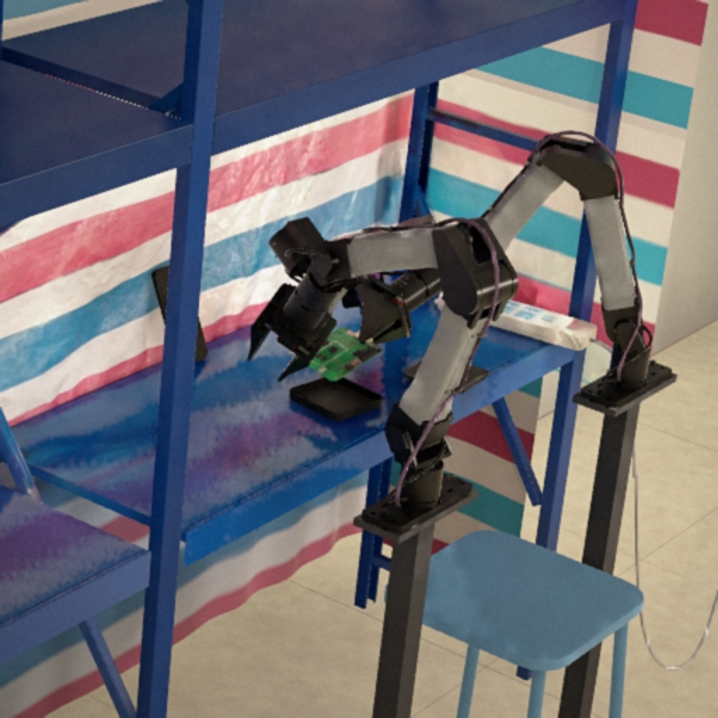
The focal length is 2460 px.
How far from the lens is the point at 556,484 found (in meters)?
4.43

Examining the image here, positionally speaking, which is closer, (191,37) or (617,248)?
(191,37)

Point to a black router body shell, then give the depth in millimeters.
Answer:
[314, 397], 3931 millimeters

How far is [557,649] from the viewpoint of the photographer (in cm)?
382.6

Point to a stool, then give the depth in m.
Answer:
(522, 605), 3.948 m

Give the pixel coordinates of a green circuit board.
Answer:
(340, 356)

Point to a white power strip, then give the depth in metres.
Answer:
(516, 317), 4.258 metres

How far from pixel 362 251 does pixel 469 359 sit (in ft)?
0.73

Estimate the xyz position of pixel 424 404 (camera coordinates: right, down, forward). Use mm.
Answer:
(93, 65, 3493)

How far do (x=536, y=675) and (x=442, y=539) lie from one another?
0.90 m

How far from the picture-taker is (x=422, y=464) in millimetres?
3530

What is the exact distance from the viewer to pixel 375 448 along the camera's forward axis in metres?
3.84

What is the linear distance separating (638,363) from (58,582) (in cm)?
115.9

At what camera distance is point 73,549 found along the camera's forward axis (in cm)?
339.4

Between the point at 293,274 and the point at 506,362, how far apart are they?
0.64 meters

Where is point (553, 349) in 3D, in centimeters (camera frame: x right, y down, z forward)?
(33.6, -1.6, 425.3)

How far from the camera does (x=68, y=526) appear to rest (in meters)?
3.45

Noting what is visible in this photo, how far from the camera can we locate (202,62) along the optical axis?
315.7cm

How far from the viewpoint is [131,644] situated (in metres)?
4.25

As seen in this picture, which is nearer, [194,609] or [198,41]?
[198,41]

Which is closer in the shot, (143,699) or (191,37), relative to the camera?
(191,37)
